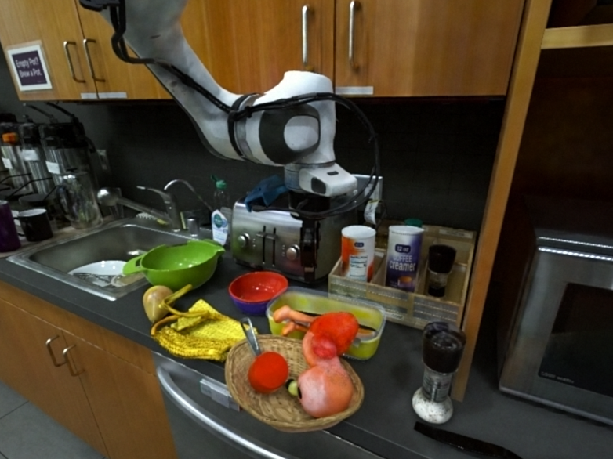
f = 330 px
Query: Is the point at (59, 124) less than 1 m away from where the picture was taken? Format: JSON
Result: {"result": false}
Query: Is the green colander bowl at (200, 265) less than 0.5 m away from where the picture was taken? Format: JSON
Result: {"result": false}
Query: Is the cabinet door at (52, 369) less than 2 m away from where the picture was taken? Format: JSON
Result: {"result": true}
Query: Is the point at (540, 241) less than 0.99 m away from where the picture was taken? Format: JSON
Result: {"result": true}
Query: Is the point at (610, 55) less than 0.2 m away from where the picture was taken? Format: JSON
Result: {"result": false}
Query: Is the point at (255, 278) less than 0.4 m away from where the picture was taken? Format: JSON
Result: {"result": false}
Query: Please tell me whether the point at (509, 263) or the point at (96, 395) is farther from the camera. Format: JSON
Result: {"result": "point at (96, 395)"}
